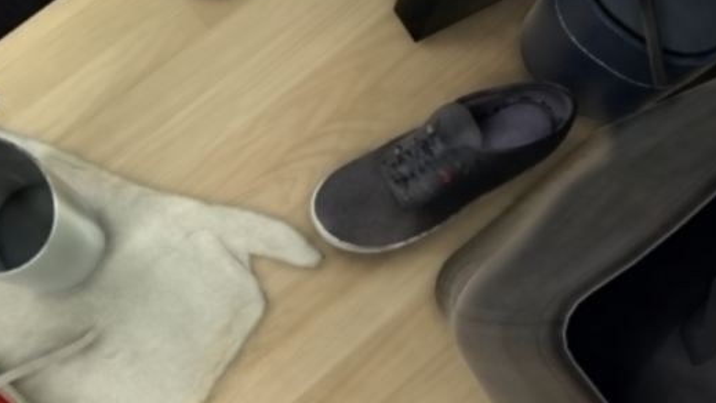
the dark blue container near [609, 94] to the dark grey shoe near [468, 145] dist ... 12 cm
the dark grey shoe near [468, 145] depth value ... 61 cm
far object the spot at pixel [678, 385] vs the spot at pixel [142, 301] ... the spot at pixel [142, 301]
